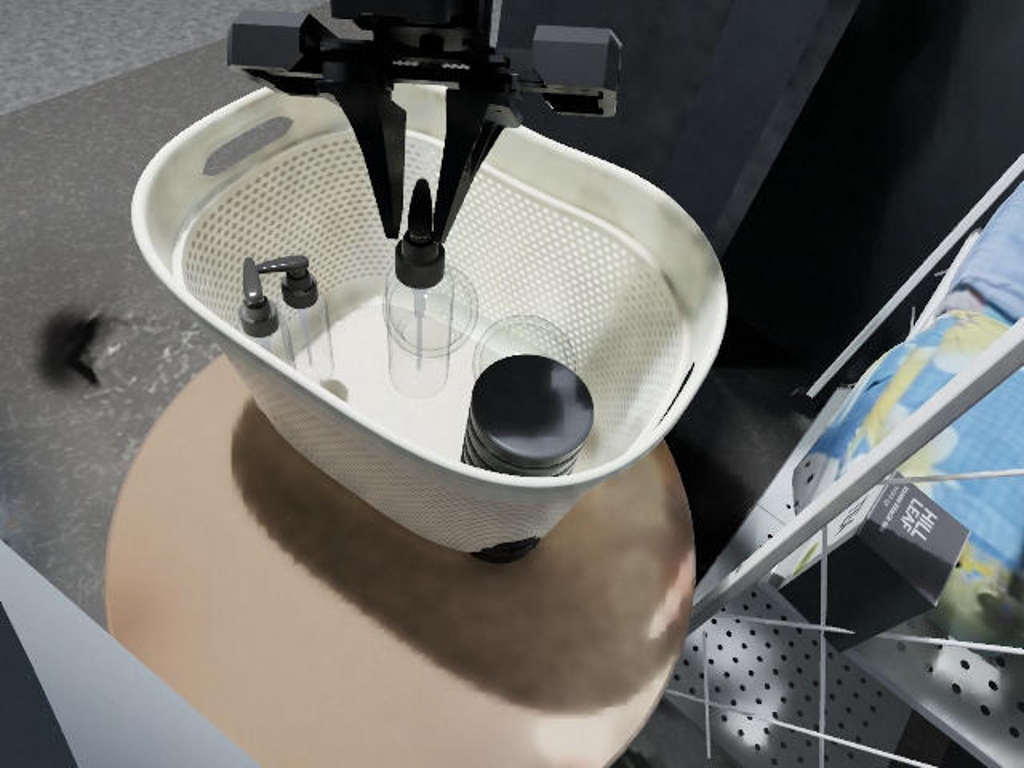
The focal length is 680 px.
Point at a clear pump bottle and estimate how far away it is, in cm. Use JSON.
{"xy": [421, 303], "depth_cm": 37.9}
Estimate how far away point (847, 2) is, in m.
0.838
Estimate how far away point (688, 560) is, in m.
0.574
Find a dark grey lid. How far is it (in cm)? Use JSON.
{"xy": [509, 420], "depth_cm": 41.5}
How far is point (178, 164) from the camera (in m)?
0.458
